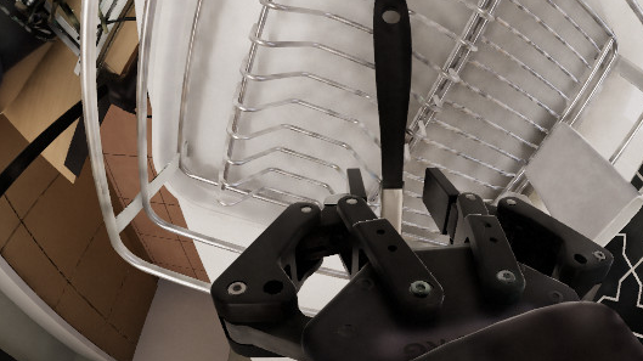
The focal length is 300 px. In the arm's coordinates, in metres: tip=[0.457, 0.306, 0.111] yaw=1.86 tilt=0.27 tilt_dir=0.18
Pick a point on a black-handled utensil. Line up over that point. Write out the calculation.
Black-handled utensil: pixel (398, 79)
Spot straight below the gripper: (386, 157)
Gap right in the image: about 0.005 m
Gap up in the image: about 0.044 m
Image right, in the arm's axes = (cos(yaw), sin(yaw)) = (cos(1.86), sin(1.86)) = (-0.285, 0.958)
Image up, in the arm's axes = (-sin(yaw), cos(yaw)) = (-0.958, -0.285)
Move = gap right * image right + gap up * image up = 0.005 * (-0.285, 0.958) + 0.044 * (-0.958, -0.285) = (-0.044, -0.008) m
New position = tip + move = (0.457, 0.306) + (-0.044, -0.008) = (0.413, 0.298) m
Length of the move = sqrt((-0.044)^2 + (-0.008)^2) = 0.045 m
Lined up to begin with (within 0.02 m)? 0.045 >= 0.02, so no
